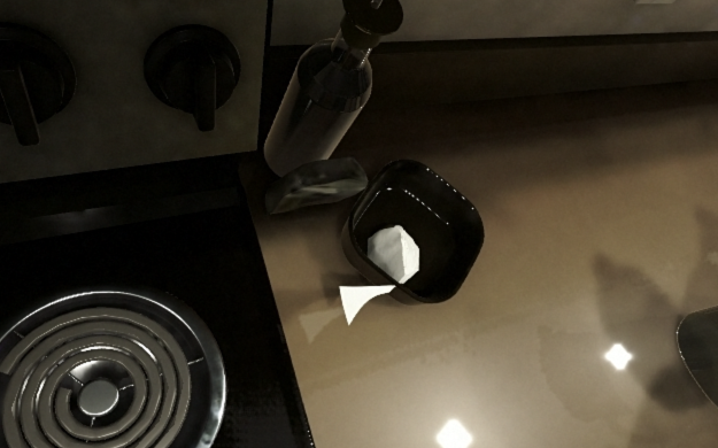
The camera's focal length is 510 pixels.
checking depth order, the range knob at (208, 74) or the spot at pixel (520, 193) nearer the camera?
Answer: range knob at (208, 74)
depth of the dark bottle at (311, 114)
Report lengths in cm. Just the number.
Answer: 42.3
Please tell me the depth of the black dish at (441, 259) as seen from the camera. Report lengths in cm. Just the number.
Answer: 55.9
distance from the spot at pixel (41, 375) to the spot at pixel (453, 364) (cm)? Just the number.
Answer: 36.9
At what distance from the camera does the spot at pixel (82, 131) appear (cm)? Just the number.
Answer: 31.4
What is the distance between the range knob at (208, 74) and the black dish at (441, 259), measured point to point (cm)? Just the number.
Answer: 34.5
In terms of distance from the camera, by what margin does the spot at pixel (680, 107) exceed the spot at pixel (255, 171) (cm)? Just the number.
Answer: 30.4
